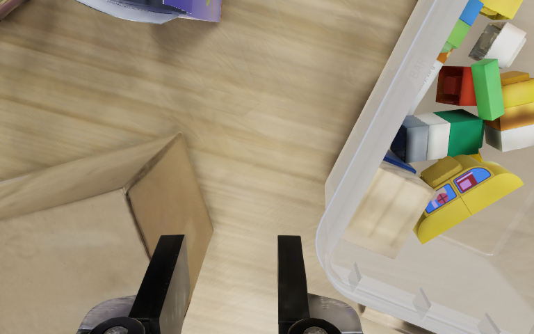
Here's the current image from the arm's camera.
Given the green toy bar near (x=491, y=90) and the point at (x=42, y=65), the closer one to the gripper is the green toy bar near (x=491, y=90).
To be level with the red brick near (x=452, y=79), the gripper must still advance 257 millimetres.
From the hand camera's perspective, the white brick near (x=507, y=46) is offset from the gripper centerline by 31 millimetres up.
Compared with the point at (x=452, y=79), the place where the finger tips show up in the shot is lower.
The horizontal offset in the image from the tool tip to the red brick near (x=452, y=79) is 167 millimetres to the right.
